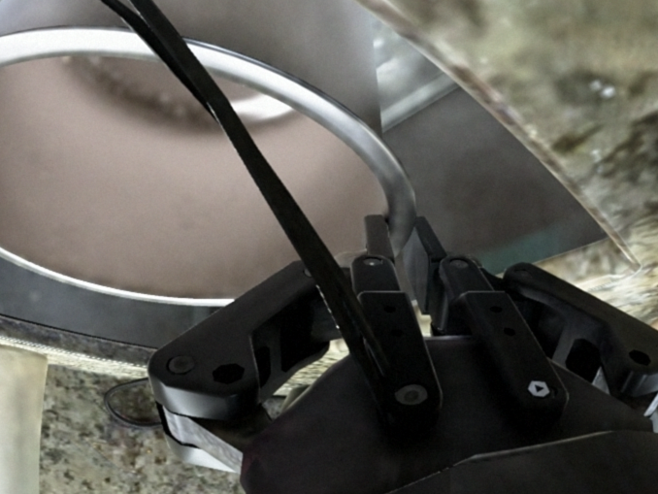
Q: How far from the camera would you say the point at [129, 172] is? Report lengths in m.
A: 0.257 metres
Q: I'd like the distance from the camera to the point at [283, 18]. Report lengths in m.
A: 0.110 metres
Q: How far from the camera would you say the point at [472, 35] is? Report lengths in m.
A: 0.054 metres
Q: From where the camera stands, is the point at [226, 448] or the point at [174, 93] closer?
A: the point at [226, 448]
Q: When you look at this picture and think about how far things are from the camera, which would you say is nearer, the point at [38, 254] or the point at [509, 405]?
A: the point at [509, 405]
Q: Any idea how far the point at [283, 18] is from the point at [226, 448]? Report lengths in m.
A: 0.105 metres
